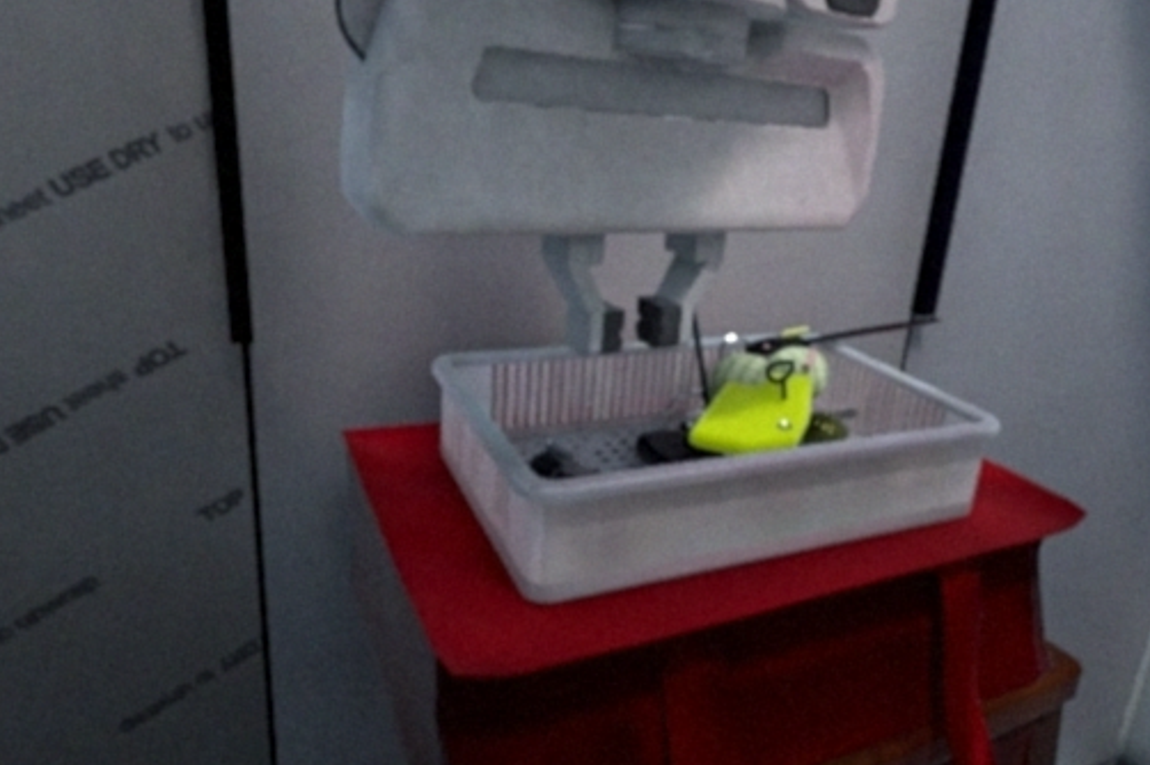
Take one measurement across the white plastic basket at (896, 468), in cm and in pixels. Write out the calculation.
True size ≈ 23.9 cm
Opposite edges: (456, 480), (982, 449)
Apparent size = √((982 − 456)² + (480 − 449)²) = 527 px
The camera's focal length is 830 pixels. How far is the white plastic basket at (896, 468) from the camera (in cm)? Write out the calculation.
Distance = focal length × true size / apparent size = 830 × 23.9 / 527 = 37.6 cm
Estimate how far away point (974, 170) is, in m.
0.596
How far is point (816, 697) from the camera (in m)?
0.356
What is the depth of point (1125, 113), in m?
0.652
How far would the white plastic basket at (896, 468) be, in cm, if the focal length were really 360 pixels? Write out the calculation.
Distance = focal length × true size / apparent size = 360 × 23.9 / 527 = 16.3 cm
